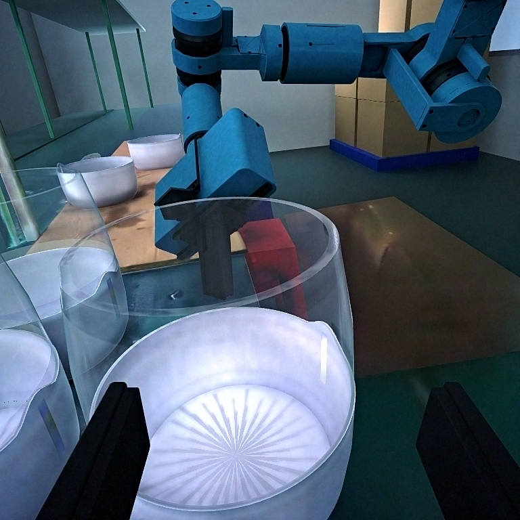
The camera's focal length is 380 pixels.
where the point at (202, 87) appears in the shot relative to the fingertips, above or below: above
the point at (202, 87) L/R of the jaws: left
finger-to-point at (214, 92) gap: 43.9 cm
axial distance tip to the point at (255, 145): 29.7 cm
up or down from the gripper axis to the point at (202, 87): up
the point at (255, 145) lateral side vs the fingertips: left
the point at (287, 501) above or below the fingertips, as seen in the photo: below
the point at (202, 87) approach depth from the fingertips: 42.8 cm
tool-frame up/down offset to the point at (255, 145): 1.2 cm up
